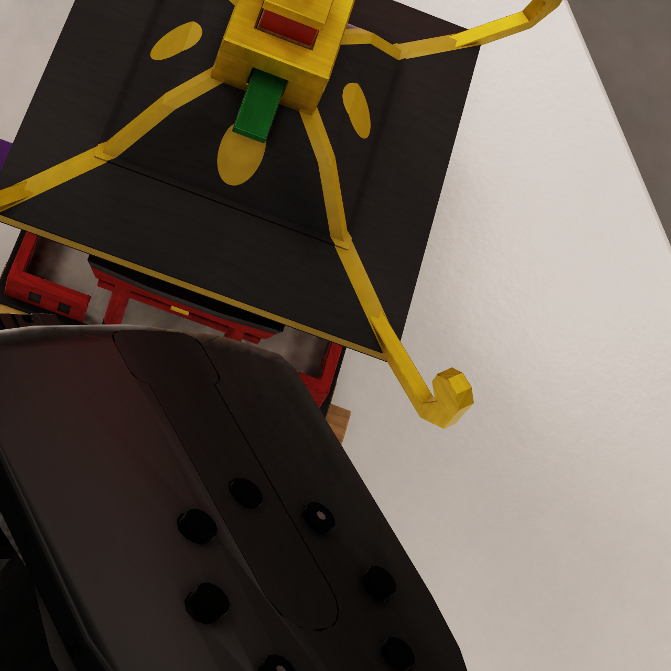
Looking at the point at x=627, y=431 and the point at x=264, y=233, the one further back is the point at x=627, y=431.
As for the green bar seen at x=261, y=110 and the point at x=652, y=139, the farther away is the point at x=652, y=139.
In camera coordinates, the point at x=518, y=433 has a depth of 68 cm.
